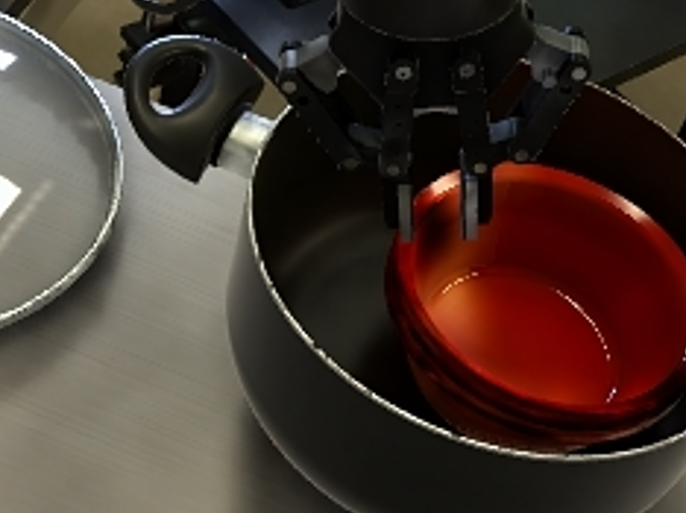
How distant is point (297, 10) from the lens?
3.387 feet

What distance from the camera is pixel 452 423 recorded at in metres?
0.801

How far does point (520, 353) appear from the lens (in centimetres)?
82.6

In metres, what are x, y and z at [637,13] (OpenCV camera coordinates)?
(0.196, -0.162, 1.104)

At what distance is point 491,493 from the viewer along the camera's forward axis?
70.1cm

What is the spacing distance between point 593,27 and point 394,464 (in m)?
0.470

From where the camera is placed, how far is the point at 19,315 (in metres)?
0.791

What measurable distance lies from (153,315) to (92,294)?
0.104ft

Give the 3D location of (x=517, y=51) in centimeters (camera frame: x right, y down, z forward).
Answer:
(7.1, -8.3, 67.3)

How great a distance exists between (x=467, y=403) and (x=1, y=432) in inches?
8.30

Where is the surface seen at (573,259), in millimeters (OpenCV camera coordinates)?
(118, 1, 856)

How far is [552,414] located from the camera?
2.475ft

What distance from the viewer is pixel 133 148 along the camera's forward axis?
2.929 feet

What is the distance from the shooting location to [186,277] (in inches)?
33.15

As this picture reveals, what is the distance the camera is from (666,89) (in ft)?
8.223
